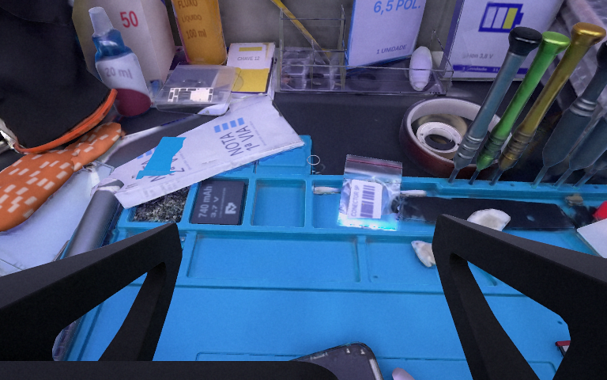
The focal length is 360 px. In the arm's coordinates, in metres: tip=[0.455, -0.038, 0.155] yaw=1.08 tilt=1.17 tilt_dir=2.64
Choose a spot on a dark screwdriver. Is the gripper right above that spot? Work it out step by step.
Dark screwdriver: at (568, 132)
Spot straight below the gripper: (302, 329)
Gap right in the image ≈ 0.161 m
Gap up in the image ≈ 0.097 m
Image right, in the arm's axes = (cos(yaw), sin(yaw)) = (cos(1.08), sin(1.08)) = (0.471, 0.882)
Image up, in the arm's axes = (-sin(yaw), cos(yaw)) = (-0.882, 0.471)
Move = gap right · image right + gap up · image up = 0.161 · (0.471, 0.882) + 0.097 · (-0.882, 0.471) = (-0.010, 0.188) m
New position = tip + move = (0.455, -0.038) + (-0.010, 0.188) = (0.445, 0.150) m
Distance to move = √((-0.010)² + 0.188²) = 0.188 m
Lined up (within 0.02 m)? 0.188 ≥ 0.02, so no
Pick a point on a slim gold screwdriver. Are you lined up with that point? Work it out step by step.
Slim gold screwdriver: at (585, 34)
Spot straight below the gripper: (302, 329)
Gap right in the image ≈ 0.138 m
Gap up in the image ≈ 0.104 m
Image right, in the arm's axes = (cos(yaw), sin(yaw)) = (cos(1.08), sin(1.08)) = (0.471, 0.882)
Image up, in the arm's axes = (-sin(yaw), cos(yaw)) = (-0.882, 0.471)
Move = gap right · image right + gap up · image up = 0.138 · (0.471, 0.882) + 0.104 · (-0.882, 0.471) = (-0.027, 0.171) m
New position = tip + move = (0.455, -0.038) + (-0.027, 0.171) = (0.428, 0.133) m
Distance to move = √((-0.027)² + 0.171²) = 0.173 m
Lined up (within 0.02 m)? 0.173 ≥ 0.02, so no
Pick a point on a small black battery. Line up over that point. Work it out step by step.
Small black battery: at (219, 195)
Spot straight below the gripper: (302, 329)
Gap right in the image ≈ -0.060 m
Gap up in the image ≈ 0.091 m
Image right, in the arm's axes = (cos(yaw), sin(yaw)) = (cos(1.08), sin(1.08)) = (0.471, 0.882)
Image up, in the arm's axes = (-sin(yaw), cos(yaw)) = (-0.882, 0.471)
Move = gap right · image right + gap up · image up = -0.060 · (0.471, 0.882) + 0.091 · (-0.882, 0.471) = (-0.109, -0.010) m
New position = tip + move = (0.455, -0.038) + (-0.109, -0.010) = (0.346, -0.048) m
Distance to move = √((-0.109)² + (-0.010)²) = 0.109 m
Lined up before moving (within 0.02 m)? 0.109 ≥ 0.02, so no
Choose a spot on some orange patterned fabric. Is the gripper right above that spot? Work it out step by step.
Orange patterned fabric: at (24, 189)
Spot straight below the gripper: (302, 329)
Gap right in the image ≈ -0.189 m
Gap up in the image ≈ 0.087 m
Image right, in the arm's axes = (cos(yaw), sin(yaw)) = (cos(1.08), sin(1.08)) = (0.471, 0.882)
Image up, in the arm's axes = (-sin(yaw), cos(yaw)) = (-0.882, 0.471)
Move = gap right · image right + gap up · image up = -0.189 · (0.471, 0.882) + 0.087 · (-0.882, 0.471) = (-0.166, -0.126) m
New position = tip + move = (0.455, -0.038) + (-0.166, -0.126) = (0.289, -0.164) m
Distance to move = √((-0.166)² + (-0.126)²) = 0.208 m
Lined up (within 0.02 m)? 0.208 ≥ 0.02, so no
